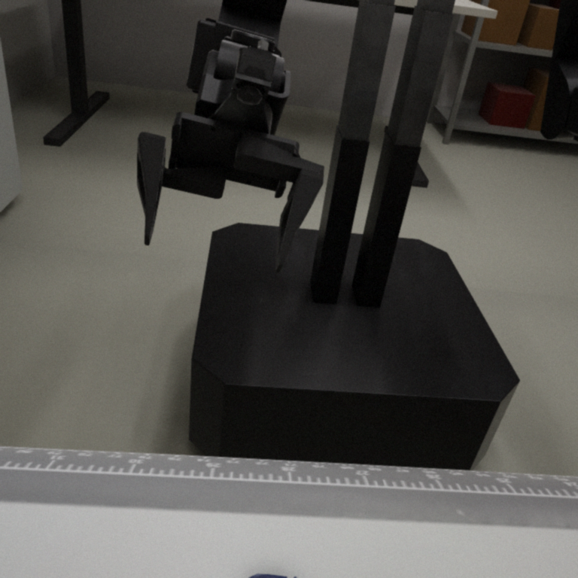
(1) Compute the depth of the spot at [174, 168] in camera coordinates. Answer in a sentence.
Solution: The spot at [174, 168] appears at a camera distance of 18.6 inches.
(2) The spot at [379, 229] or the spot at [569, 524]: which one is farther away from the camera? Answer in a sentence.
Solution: Of the spot at [379, 229] and the spot at [569, 524], the one with the larger depth is the spot at [379, 229].
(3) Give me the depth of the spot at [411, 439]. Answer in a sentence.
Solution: The distance from the camera to the spot at [411, 439] is 39.8 inches.
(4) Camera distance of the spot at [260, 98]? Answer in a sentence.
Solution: The picture puts the spot at [260, 98] at a depth of 15.1 inches.
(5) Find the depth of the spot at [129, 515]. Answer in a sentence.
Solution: The distance from the camera to the spot at [129, 515] is 6.2 inches.
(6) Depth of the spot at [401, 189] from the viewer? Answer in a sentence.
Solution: The spot at [401, 189] sits 40.3 inches from the camera.
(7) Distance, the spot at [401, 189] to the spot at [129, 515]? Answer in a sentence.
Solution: Between the spot at [401, 189] and the spot at [129, 515], the distance is 36.8 inches.
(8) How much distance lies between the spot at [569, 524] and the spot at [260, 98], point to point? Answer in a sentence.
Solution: From the spot at [569, 524] to the spot at [260, 98] it is 12.4 inches.
